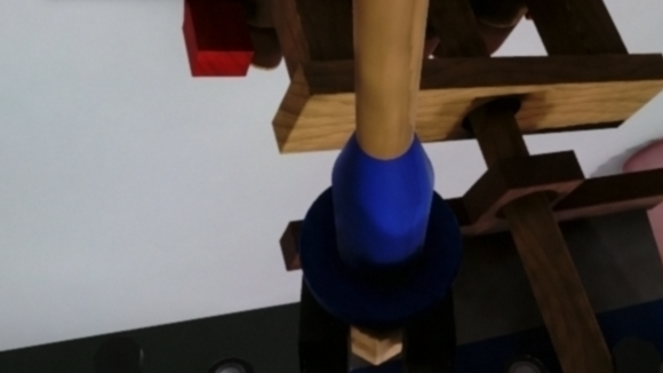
From the fingertips, the distance to the wedge near (217, 33) comes to 0.101 m.
Counting only the direction the gripper points, the wooden bracket near (583, 86) is ahead of the jaw tips by 0.082 m.
Compared with the fingertips, the wooden bracket near (583, 86) sits off to the side by 0.059 m to the right.
